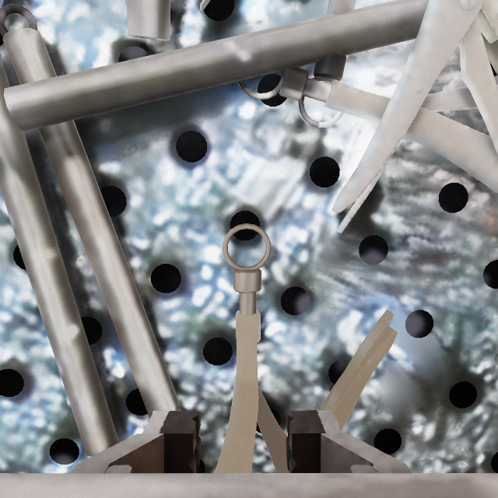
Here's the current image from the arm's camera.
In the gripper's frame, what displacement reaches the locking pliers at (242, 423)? 0.2 centimeters left, 3.6 centimeters down, 7.6 centimeters forward
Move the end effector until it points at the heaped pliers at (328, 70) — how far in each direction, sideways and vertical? 4.0 centimeters right, 14.2 centimeters up
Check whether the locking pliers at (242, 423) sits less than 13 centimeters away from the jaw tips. yes
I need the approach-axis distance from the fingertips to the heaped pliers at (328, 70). approx. 6.5 centimeters
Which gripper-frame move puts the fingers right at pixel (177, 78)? 3.0 centimeters left, 13.3 centimeters up, 5.1 centimeters forward
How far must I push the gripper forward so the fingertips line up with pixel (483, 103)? approx. 5.7 centimeters
